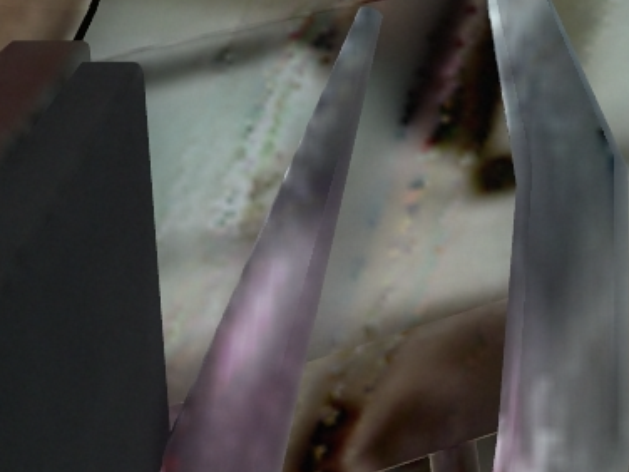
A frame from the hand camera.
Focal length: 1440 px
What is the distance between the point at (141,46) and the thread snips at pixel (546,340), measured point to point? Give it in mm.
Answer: I get 67 mm.
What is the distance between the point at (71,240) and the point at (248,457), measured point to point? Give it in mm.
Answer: I get 24 mm.
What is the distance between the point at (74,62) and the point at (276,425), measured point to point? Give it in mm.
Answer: I get 23 mm.
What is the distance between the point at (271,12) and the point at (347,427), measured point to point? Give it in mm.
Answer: I get 41 mm.
